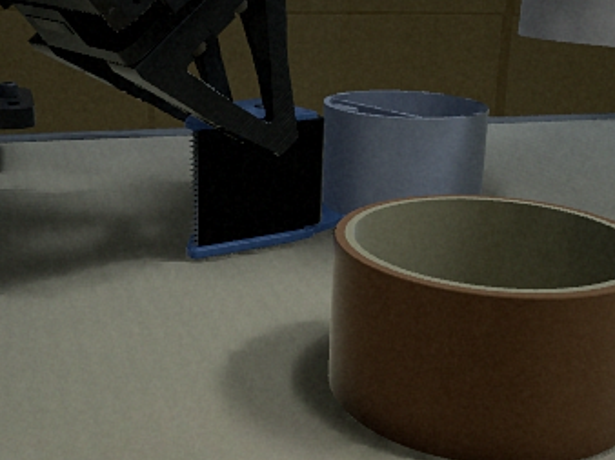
1. Can you see whether pixel (221, 166) or the brown tape roll at (452, 311) is farther from the camera?
Pixel (221, 166)
2. Using depth, how far is the brown tape roll at (452, 311) from pixel (373, 359), in cm?
2.7 cm
3. Give me the depth of pixel (51, 11). Use cm.
29.1 cm
4. What's the camera depth reading for pixel (373, 359), in cm?
22.4 cm
5. please estimate depth for pixel (159, 70)
Use cm.
28.5 cm
6. What's the camera's distance to pixel (484, 420), in cm?
21.2 cm
